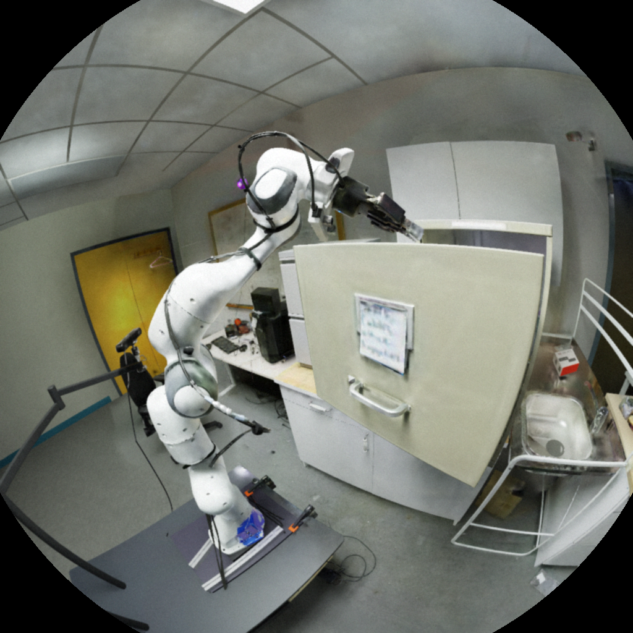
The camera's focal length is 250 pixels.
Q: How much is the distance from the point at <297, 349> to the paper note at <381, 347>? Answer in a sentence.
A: The direct distance between the point at <297, 349> and the paper note at <381, 347> works out to 1134 mm.
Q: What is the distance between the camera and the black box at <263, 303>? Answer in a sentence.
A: The black box at <263, 303> has a depth from the camera of 1768 mm.
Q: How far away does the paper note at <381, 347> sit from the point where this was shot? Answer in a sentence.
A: In this image, the depth of the paper note at <381, 347> is roughly 304 mm.
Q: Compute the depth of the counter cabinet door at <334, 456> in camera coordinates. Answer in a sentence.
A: In this image, the depth of the counter cabinet door at <334, 456> is roughly 1378 mm.
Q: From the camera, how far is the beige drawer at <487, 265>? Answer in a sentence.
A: The depth of the beige drawer at <487, 265> is 176 mm.
